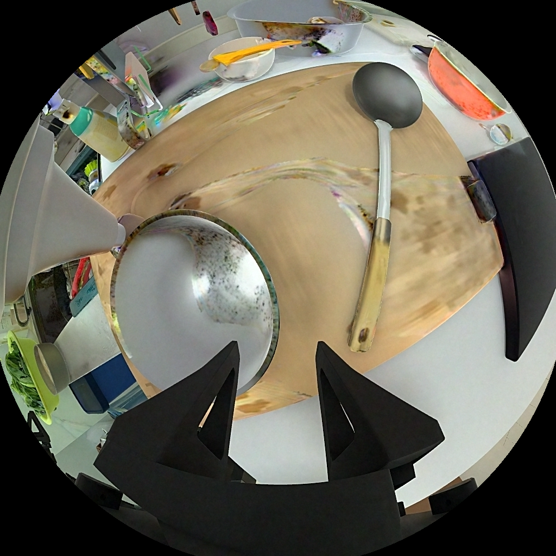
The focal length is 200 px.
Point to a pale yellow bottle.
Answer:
[105,136]

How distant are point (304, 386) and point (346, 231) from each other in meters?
0.172

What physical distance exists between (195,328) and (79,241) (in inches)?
5.87

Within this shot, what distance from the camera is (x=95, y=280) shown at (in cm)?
21.6

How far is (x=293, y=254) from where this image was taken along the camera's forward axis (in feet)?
0.635

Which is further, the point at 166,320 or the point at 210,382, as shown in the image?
the point at 166,320

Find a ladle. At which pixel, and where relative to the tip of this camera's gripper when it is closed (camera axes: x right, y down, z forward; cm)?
(388,108), offset (14.8, -26.7, 6.3)

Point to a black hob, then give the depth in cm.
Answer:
[485, 188], 15.1 cm

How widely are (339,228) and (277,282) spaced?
0.270 feet

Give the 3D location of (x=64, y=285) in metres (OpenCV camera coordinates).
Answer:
(-0.778, 0.027, 0.426)

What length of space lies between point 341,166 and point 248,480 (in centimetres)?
85.6

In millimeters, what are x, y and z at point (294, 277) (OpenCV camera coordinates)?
(16, 0, 195)

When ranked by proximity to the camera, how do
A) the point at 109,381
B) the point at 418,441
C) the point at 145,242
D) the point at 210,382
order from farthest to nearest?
the point at 109,381 > the point at 145,242 > the point at 210,382 > the point at 418,441

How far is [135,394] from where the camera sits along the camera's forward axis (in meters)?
0.620

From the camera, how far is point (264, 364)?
0.130 meters

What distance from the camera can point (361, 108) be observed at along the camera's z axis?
16.6 centimetres

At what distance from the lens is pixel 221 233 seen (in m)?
0.176

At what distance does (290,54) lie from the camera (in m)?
0.189

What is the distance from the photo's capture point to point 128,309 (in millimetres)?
159

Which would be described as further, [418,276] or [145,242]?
[418,276]
